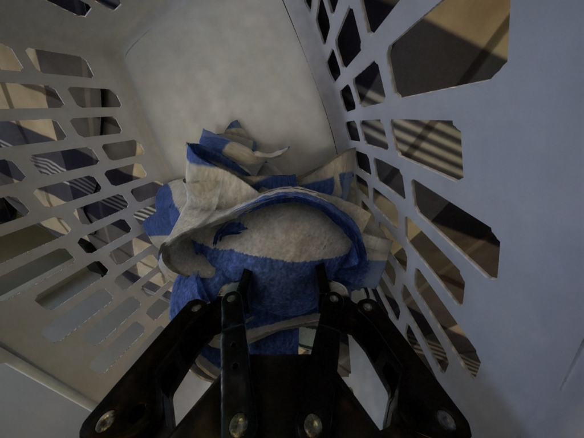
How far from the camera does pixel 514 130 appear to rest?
4.7 centimetres

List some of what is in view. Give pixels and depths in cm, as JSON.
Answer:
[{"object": "white laundry basket", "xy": [172, 59], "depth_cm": 25.3}]

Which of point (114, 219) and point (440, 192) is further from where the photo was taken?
point (114, 219)

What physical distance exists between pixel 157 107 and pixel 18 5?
126mm

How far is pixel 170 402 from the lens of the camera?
0.291ft

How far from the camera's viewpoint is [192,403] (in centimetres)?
28.5

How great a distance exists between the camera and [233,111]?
26.7 centimetres

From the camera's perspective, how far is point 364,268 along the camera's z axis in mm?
164

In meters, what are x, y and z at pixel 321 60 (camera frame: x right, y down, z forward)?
(0.033, -0.178, 0.214)

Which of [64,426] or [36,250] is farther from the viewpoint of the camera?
[64,426]

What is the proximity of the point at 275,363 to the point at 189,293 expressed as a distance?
87 mm

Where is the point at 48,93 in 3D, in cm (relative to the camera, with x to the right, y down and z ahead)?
(-39.8, -20.4, 31.1)

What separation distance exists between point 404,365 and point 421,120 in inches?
8.95

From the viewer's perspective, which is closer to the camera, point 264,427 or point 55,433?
point 264,427

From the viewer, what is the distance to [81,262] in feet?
0.777

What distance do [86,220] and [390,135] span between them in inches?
25.42

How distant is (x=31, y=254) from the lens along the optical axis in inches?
8.06

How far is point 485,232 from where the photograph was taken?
0.808 feet
